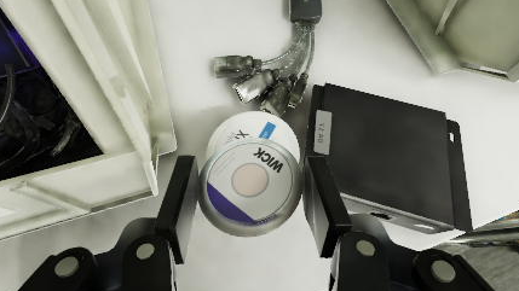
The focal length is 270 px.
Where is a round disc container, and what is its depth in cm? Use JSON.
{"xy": [249, 193], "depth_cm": 11.3}
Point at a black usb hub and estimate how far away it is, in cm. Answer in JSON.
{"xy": [284, 93], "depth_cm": 21.5}
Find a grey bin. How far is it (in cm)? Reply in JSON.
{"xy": [103, 25], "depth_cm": 14.9}
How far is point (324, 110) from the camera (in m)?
0.188
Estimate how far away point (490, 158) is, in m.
0.203
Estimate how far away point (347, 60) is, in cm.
24.2
